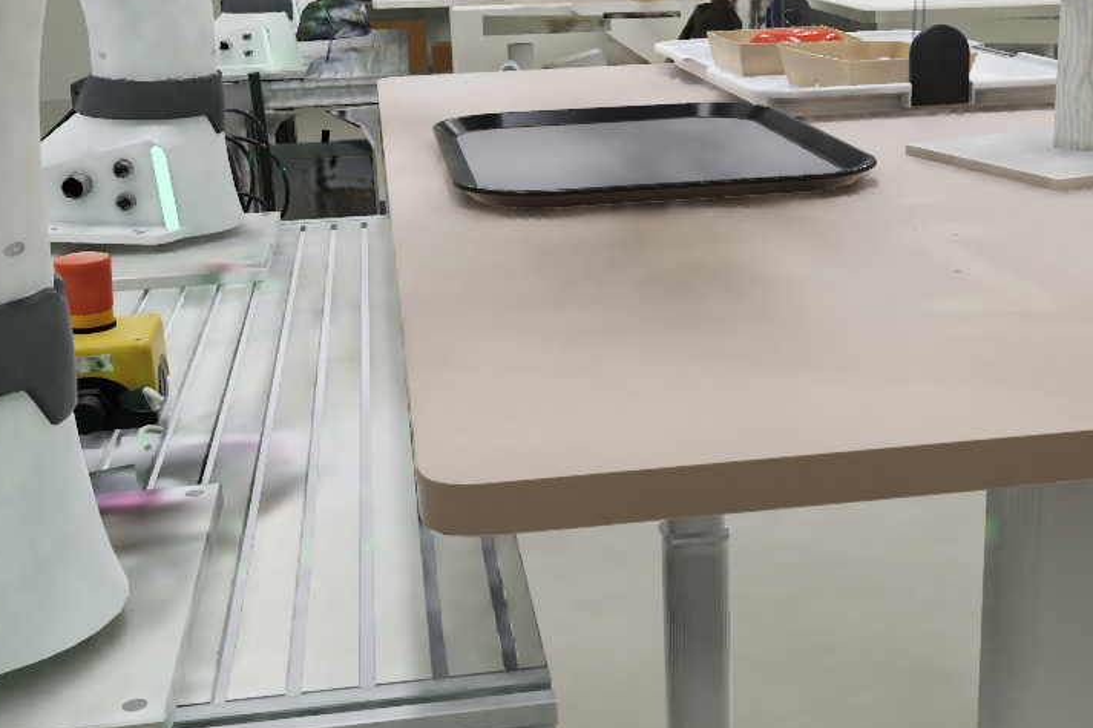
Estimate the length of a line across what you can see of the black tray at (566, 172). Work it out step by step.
Actual size: about 27.1 cm
Opposite edges: (444, 164), (847, 143)
Size in pixels = sqrt((847 - 444)^2 + (164 - 143)^2) = 404 px
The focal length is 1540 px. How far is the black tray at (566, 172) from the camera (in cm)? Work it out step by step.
Depth = focal length * actual size / size in pixels = 1540 * 27.1 / 404 = 103.3 cm
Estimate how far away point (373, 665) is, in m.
0.661
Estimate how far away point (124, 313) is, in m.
1.221
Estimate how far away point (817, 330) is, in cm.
64.9
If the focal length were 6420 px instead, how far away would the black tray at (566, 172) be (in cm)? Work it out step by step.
Depth = focal length * actual size / size in pixels = 6420 * 27.1 / 404 = 430.6 cm
